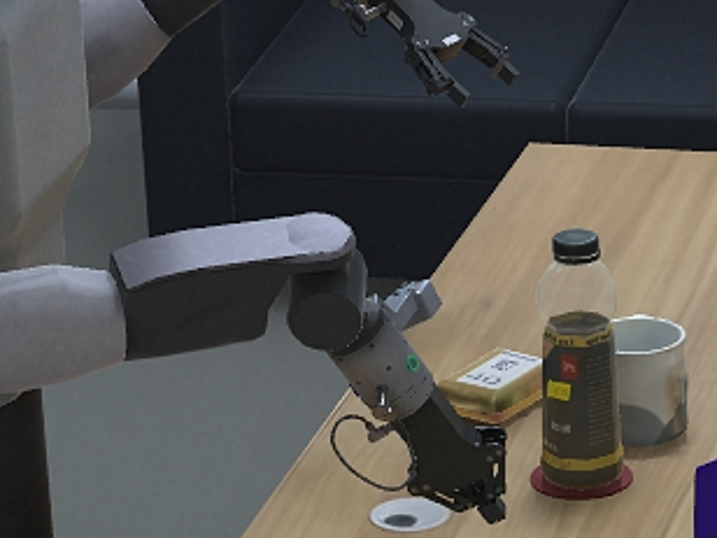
At what distance from the camera does the clear plastic bottle near (566, 432) appear? Reply in plain English.
Roughly 3.67 metres from the viewpoint.

Which of these two is further from the camera: the surface at (517, 369), the surface at (345, 364)? Reply in plain English.
The more distant is the surface at (517, 369).

What's the z-distance of the surface at (43, 515) from the camera? Reply in plain English.
Approximately 3.75 metres.

In three-dimensional space, how far apart are the clear plastic bottle near (566, 432) and the surface at (40, 308)? Reply in plain English.
~0.67 metres

Say how far the surface at (517, 369) is from the surface at (292, 269). Reply in plain English.
Around 0.70 metres.

Kindly provide the distance between the surface at (375, 301) and the surface at (508, 364). Reply in plain English.
My estimate is 0.58 metres.

How far is the surface at (43, 515) to the surface at (345, 364)? Reply in plain English.
approx 0.56 metres

